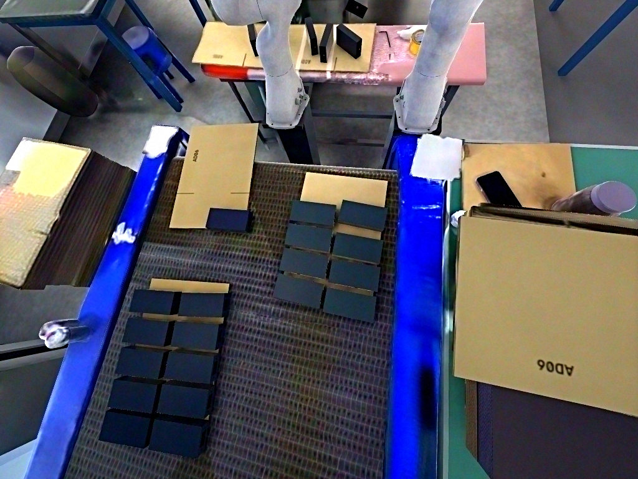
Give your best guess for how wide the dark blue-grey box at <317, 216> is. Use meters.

0.08 meters.

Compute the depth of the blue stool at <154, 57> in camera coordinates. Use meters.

1.77 meters.

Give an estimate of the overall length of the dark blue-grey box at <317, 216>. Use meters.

0.16 meters.

